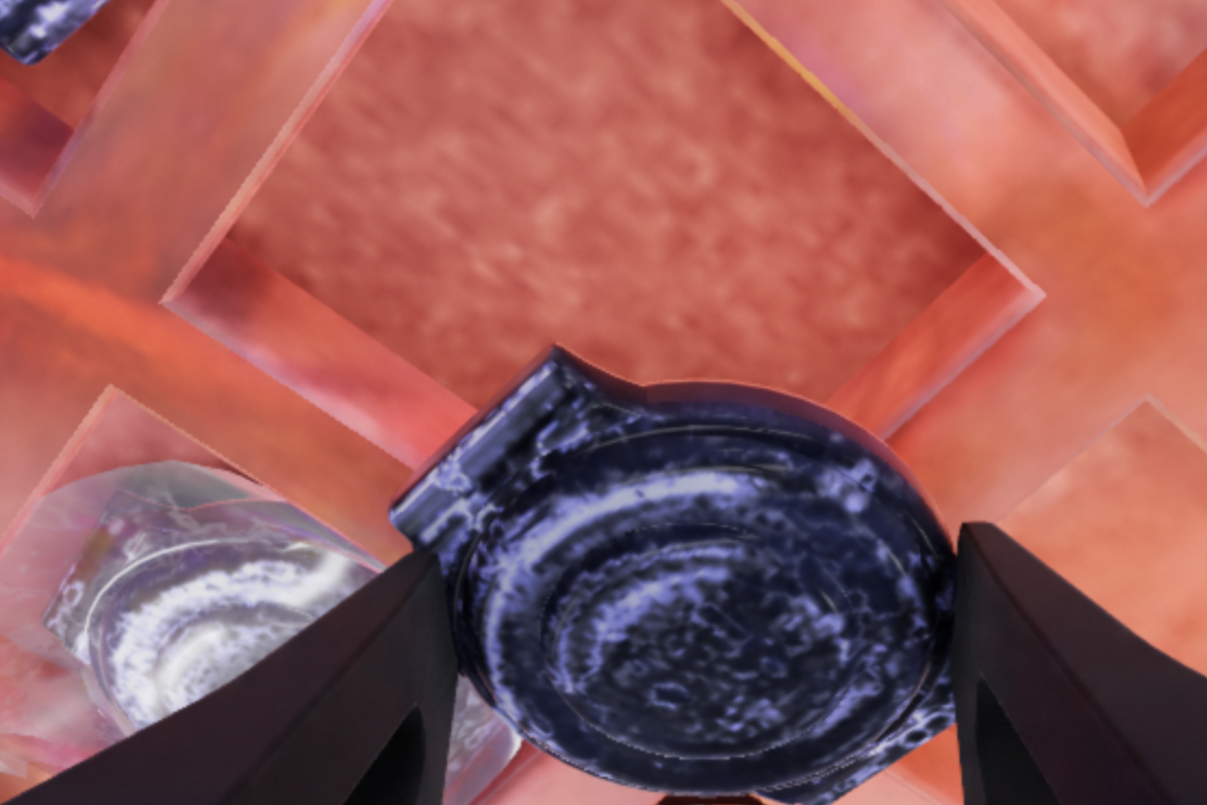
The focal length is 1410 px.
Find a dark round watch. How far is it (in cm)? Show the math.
Pixel: (708, 578)
Opposite edges: (393, 524), (952, 639)
Span in the image = sqrt((952 - 393)^2 + (639 - 524)^2) = 571 px
Actual span: about 5.1 cm
Depth = focal length * actual span / span in the image = 1410 * 5.1 / 571 = 12.6 cm
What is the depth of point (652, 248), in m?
0.151
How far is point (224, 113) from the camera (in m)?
0.128
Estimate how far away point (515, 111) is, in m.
0.142
